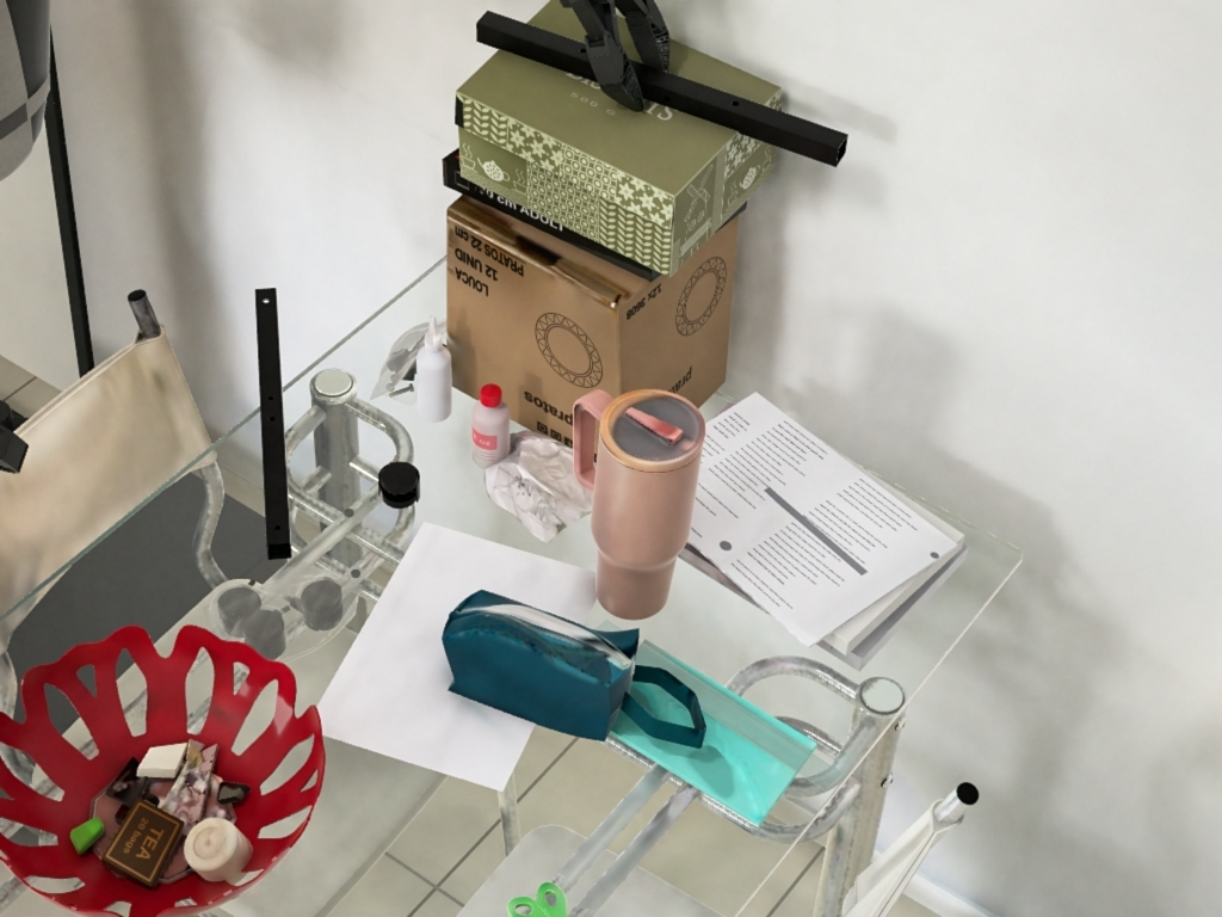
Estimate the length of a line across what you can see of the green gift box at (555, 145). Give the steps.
Physical size ≈ 30.1 cm
Endpoints: (454, 105), (731, 215)
Apparent size = √((731 − 454)² + (215 − 105)²) = 298 px
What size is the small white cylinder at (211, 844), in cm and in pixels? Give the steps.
Physical size ≈ 6.5 cm
Endpoints: (194, 827), (244, 877)
Apparent size = √((244 − 194)² + (877 − 827)²) = 71 px
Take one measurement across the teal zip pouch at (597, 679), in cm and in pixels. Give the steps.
Physical size ≈ 26.1 cm
Endpoints: (441, 641), (700, 705)
Apparent size = √((700 − 441)² + (705 − 641)²) = 267 px
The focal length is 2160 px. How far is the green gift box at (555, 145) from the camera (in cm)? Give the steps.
Depth = focal length × physical size ÷ apparent size = 2160 × 30.1 ÷ 298 = 218.2 cm
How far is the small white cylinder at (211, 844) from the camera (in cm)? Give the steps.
Depth = focal length × physical size ÷ apparent size = 2160 × 6.5 ÷ 71 = 197.7 cm
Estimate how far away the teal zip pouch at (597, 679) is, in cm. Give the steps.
Depth = focal length × physical size ÷ apparent size = 2160 × 26.1 ÷ 267 = 211.1 cm
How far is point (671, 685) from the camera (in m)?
2.129
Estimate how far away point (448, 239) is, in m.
2.310
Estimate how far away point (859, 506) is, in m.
2.280
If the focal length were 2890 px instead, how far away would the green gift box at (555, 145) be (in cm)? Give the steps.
Depth = focal length × physical size ÷ apparent size = 2890 × 30.1 ÷ 298 = 291.9 cm
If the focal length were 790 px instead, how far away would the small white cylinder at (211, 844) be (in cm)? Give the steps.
Depth = focal length × physical size ÷ apparent size = 790 × 6.5 ÷ 71 = 72.3 cm
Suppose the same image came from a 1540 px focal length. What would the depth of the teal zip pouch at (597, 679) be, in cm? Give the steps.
Depth = focal length × physical size ÷ apparent size = 1540 × 26.1 ÷ 267 = 150.5 cm
